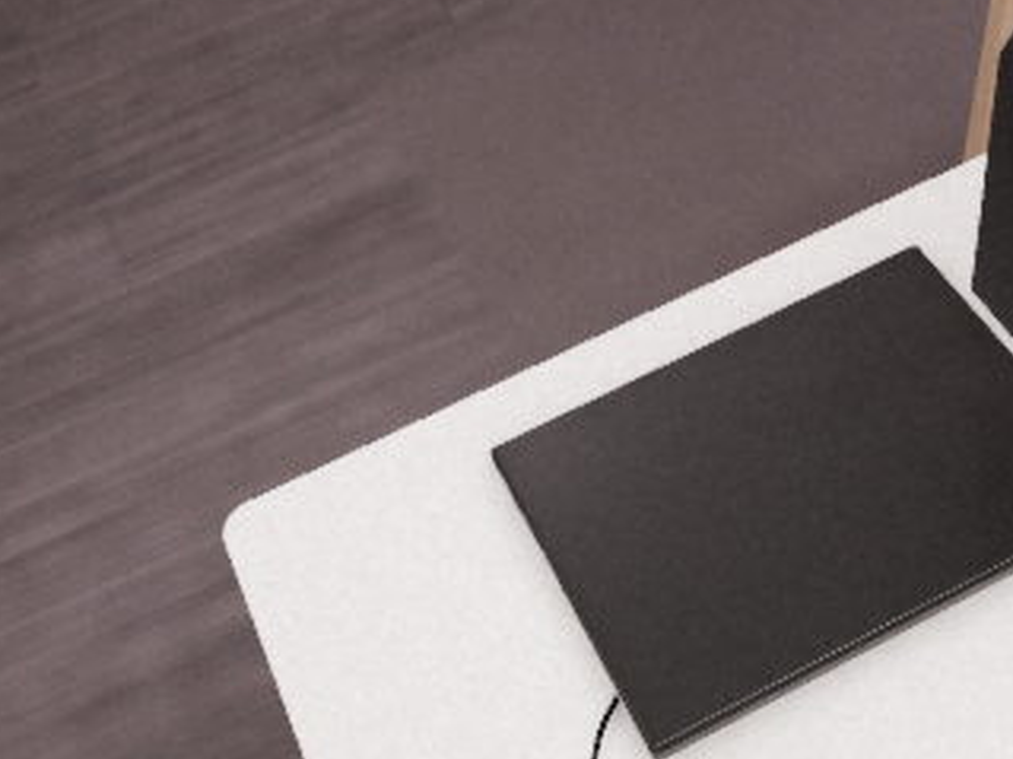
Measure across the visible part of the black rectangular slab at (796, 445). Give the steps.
Real size ≈ 26.0 cm
Edge pixels: (735, 330), (896, 634)
Size in pixels = √((896 − 735)² + (634 − 330)²) = 344 px
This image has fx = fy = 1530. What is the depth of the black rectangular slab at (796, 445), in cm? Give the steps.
Distance from the camera = focal length × real size / size in pixels = 1530 × 26.0 / 344 = 115.6 cm
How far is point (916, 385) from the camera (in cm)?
113.5
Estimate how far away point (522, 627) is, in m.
1.08
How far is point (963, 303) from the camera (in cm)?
117.7
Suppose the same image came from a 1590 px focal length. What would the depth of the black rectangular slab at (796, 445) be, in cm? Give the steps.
Distance from the camera = focal length × real size / size in pixels = 1590 × 26.0 / 344 = 120.2 cm
